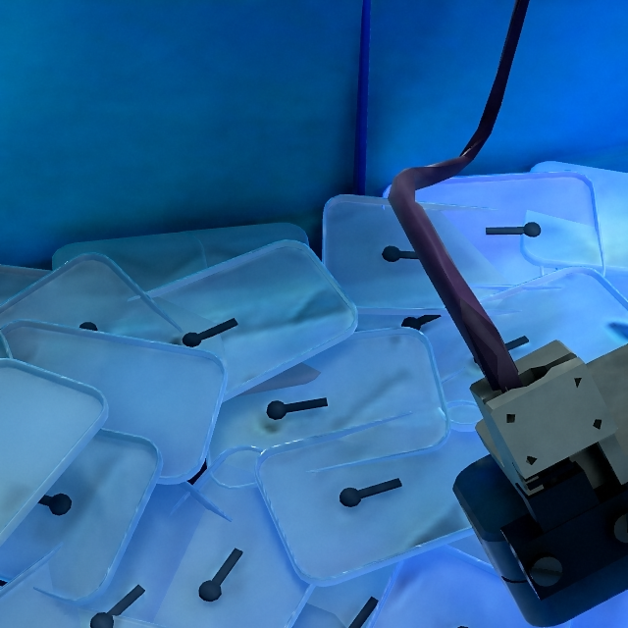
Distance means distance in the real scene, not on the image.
The segment joining the spot at pixel (97, 594) and the spot at pixel (272, 337) has a length of 11cm.
The translucent rounded plate at (298, 307) is at a depth of 44cm.
The spot at pixel (522, 72) and the translucent rounded plate at (298, 307) sit about 11cm from each other.
A straight line from the spot at pixel (65, 343) to the spot at pixel (111, 589) would be 9cm long.
The distance between the camera and the spot at pixel (111, 589) comes out to 38cm.
The spot at pixel (522, 72) sits deeper in the scene than the spot at pixel (97, 594), by 10cm.
The range from the camera to the spot at pixel (65, 343) is 43cm.
distance from the spot at pixel (49, 386) to the spot at pixel (608, 314) is roughly 18cm
